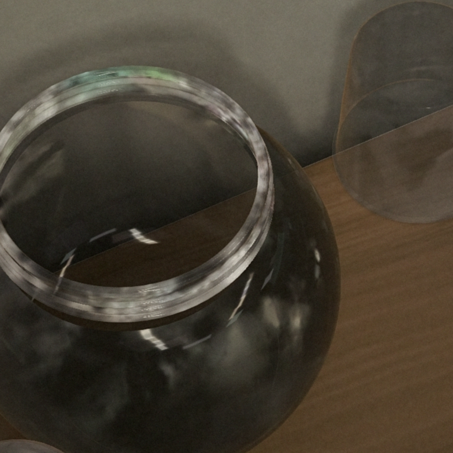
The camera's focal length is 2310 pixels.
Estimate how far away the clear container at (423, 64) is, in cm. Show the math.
Physical size ≈ 11.3 cm
Edge pixels: (405, 222), (447, 5)
Apparent size = √((447 − 405)² + (222 − 5)²) = 221 px
Depth = focal length × physical size / apparent size = 2310 × 11.3 / 221 = 118.1 cm
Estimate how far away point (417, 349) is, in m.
1.112
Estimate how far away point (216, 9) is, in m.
1.097
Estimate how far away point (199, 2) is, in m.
1.087
